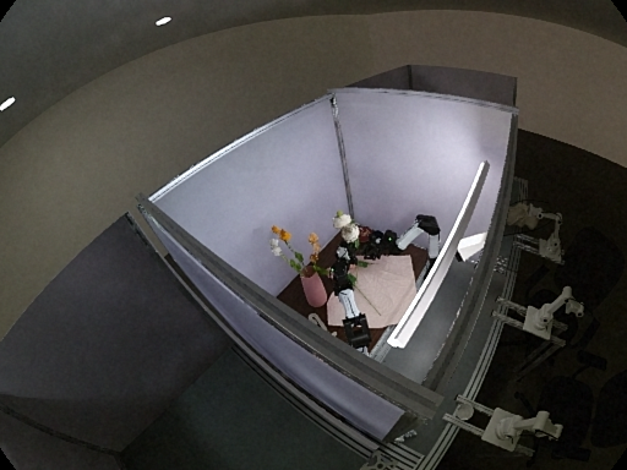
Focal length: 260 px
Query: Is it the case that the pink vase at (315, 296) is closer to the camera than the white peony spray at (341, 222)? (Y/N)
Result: N
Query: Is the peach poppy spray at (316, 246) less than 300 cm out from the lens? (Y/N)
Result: Y
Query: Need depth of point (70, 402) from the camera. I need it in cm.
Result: roughly 69.0 cm
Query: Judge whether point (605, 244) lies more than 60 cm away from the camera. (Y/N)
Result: Y
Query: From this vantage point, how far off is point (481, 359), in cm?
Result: roughly 104.8 cm
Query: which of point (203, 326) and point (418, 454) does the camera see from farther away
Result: point (203, 326)
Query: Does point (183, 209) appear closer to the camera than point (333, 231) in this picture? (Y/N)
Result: Y
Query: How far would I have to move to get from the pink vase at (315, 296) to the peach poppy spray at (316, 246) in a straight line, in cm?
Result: roughly 33.4 cm
